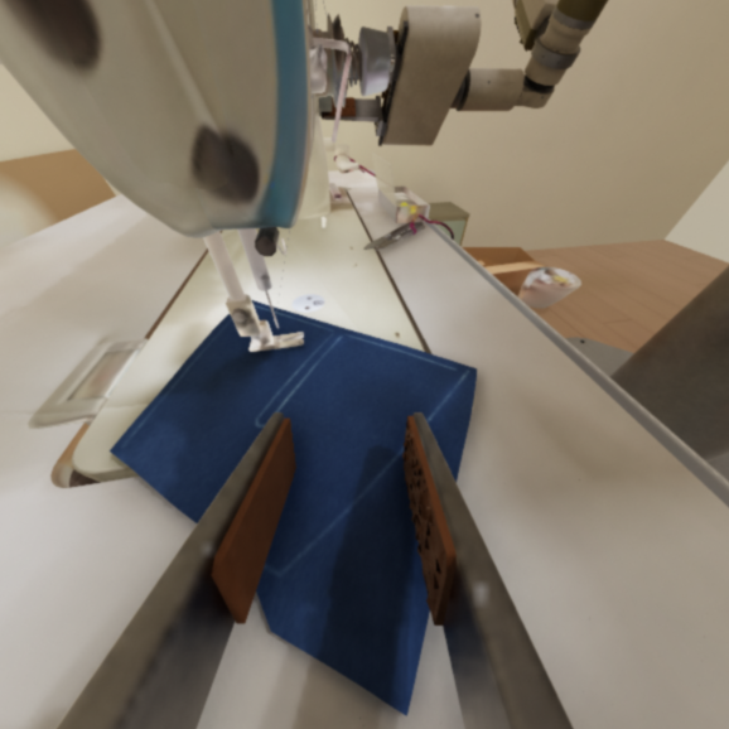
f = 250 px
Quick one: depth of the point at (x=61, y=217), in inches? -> 15 in
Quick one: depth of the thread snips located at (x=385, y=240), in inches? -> 11 in
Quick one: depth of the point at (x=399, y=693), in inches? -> 3 in
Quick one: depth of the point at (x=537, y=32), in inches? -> 12 in
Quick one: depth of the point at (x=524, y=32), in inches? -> 13 in
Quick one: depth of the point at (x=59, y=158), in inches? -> 15 in
